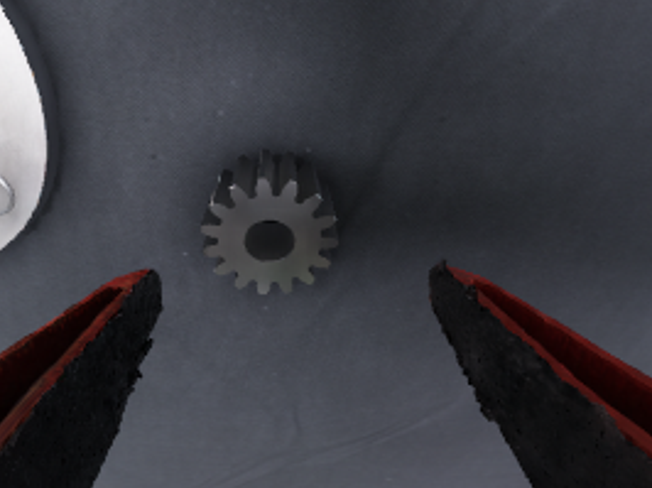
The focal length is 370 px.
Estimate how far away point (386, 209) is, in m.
0.138
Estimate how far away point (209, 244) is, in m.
0.116
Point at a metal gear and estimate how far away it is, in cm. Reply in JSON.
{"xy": [305, 246], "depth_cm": 11.5}
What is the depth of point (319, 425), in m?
0.203
